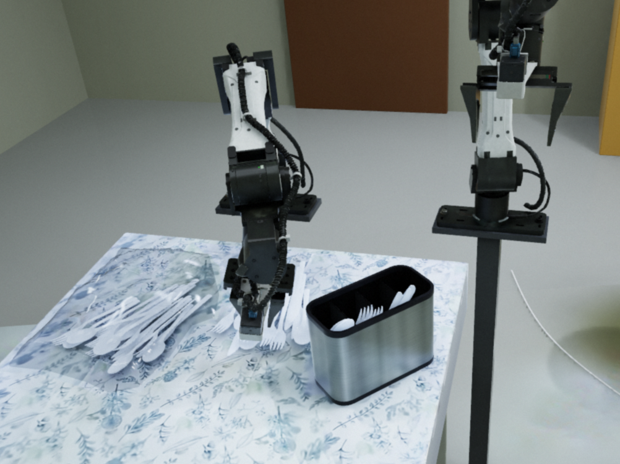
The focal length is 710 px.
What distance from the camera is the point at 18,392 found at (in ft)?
3.511

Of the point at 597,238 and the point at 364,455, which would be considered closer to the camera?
the point at 364,455

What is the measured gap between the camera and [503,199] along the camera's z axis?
1.289 meters

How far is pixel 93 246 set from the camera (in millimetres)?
2894

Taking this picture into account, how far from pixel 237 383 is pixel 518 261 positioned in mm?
1708

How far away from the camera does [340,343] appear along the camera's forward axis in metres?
0.919

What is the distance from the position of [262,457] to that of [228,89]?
20.89 inches

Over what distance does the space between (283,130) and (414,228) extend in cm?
147.9

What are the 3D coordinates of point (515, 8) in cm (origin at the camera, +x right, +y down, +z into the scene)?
(25.3, -27.4, 87.3)

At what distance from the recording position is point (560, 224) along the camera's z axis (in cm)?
269.8

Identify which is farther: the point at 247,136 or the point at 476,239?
the point at 476,239

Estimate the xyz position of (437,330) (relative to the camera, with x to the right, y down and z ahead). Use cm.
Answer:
(20.0, 15.4, 109.9)

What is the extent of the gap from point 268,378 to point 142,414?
0.186 meters

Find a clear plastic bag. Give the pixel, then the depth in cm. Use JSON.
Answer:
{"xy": [77, 317], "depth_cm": 116.3}

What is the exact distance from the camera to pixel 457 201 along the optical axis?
292.9 cm

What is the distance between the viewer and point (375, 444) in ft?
2.997

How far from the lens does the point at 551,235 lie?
263.8cm
